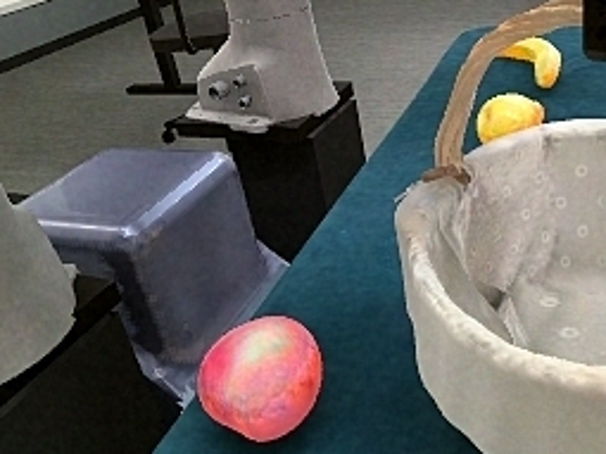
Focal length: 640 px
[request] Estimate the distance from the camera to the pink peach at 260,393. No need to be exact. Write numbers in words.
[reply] forty centimetres
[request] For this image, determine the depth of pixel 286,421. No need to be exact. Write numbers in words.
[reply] forty-one centimetres
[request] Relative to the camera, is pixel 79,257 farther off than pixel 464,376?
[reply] yes
